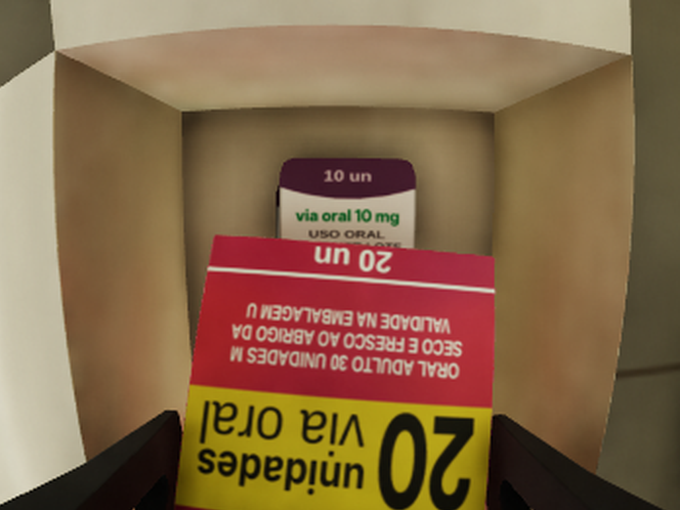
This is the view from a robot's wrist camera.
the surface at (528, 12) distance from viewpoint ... 8 cm
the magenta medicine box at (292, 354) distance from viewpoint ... 11 cm
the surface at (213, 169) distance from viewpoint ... 17 cm
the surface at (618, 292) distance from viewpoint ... 9 cm
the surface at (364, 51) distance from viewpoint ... 10 cm
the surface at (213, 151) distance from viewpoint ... 17 cm
